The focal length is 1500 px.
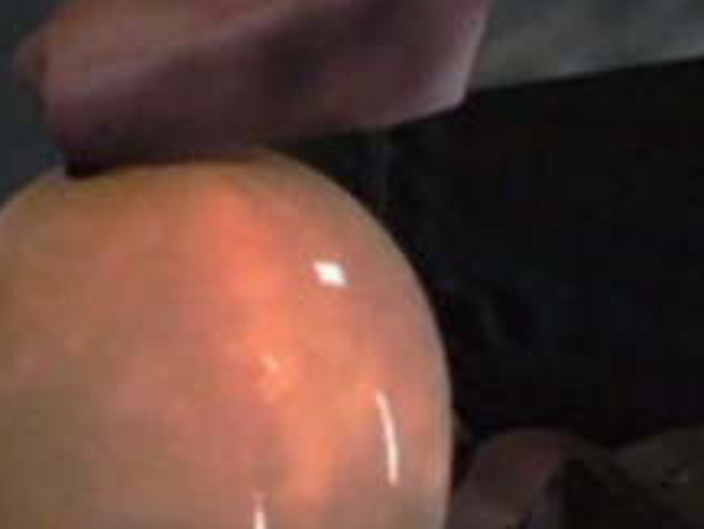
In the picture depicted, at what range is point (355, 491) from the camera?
10.3cm

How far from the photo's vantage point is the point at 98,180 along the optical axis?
10.6cm

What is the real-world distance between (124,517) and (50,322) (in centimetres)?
1.4

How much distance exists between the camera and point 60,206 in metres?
0.105

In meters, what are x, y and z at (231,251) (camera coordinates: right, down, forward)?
(-0.008, -0.001, 0.101)

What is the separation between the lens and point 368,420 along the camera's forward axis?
103 mm

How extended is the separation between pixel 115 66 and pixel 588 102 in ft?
2.238

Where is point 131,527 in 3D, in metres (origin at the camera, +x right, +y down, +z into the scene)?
(-0.015, 0.017, 0.098)

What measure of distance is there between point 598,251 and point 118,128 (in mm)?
718

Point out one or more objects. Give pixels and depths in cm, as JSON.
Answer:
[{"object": "light brown ovoid", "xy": [147, 459], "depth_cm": 9.7}]

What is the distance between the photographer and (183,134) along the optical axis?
0.344ft

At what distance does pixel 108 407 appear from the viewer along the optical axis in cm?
9.7

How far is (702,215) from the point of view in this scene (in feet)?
2.518

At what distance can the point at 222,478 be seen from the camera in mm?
98
